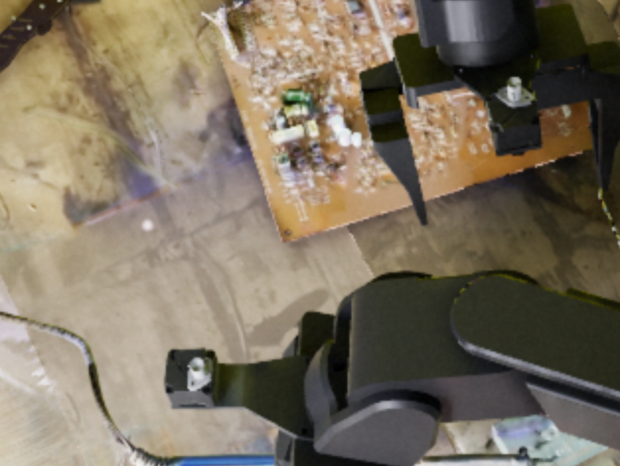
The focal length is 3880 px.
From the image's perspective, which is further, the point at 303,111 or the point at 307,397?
the point at 303,111

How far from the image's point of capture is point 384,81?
2.159 metres

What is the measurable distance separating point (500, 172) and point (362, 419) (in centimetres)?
33.0

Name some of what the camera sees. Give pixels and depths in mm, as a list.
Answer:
- dark folding knife (2, 48): 2330 mm

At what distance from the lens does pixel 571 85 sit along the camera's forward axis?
6.948 ft

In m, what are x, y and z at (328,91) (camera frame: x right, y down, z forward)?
(0.011, -0.084, 2.301)

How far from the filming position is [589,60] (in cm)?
211.3

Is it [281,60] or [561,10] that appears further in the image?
[281,60]

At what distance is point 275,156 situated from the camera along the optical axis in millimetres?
2284

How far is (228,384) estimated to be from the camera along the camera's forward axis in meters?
2.044

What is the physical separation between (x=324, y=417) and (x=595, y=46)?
0.988 ft

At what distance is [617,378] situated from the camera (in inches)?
74.89

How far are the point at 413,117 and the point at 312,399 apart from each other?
0.314 metres

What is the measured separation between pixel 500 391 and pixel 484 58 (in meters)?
0.230

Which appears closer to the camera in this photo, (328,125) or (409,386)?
(409,386)

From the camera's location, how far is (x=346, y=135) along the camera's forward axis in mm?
2276

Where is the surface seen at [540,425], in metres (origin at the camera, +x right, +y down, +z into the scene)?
(0.129, 0.108, 2.182)

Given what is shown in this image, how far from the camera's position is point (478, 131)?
2282 millimetres
